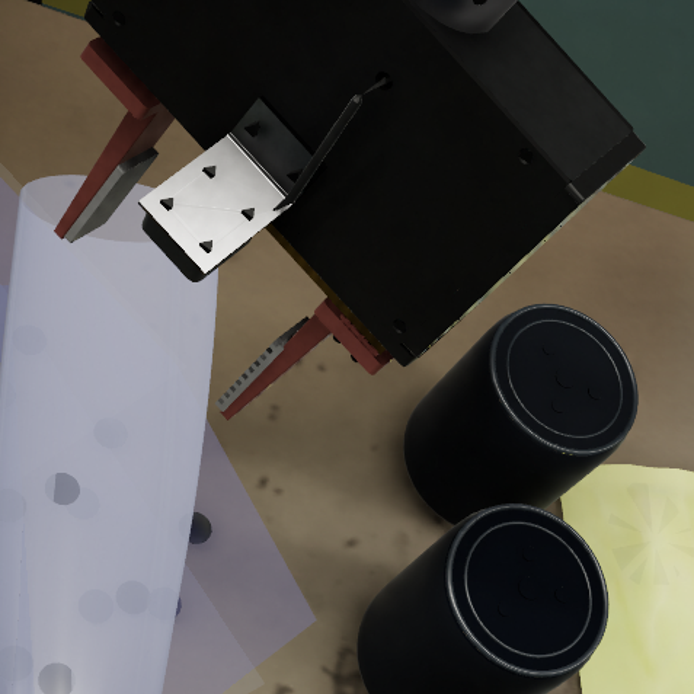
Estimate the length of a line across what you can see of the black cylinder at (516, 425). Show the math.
True span ~ 10.4 cm
Edge pixels: (432, 510), (609, 333)
Span in pixels = sqrt((609 - 432)**2 + (510 - 333)**2) = 250 px
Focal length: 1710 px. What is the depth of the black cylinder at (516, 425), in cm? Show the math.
Depth = focal length * true span / span in pixels = 1710 * 10.4 / 250 = 71.1 cm
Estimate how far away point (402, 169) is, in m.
0.47
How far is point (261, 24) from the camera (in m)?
0.47
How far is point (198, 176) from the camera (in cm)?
48.1
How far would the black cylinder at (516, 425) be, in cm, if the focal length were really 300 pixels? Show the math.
Depth = focal length * true span / span in pixels = 300 * 10.4 / 250 = 12.5 cm
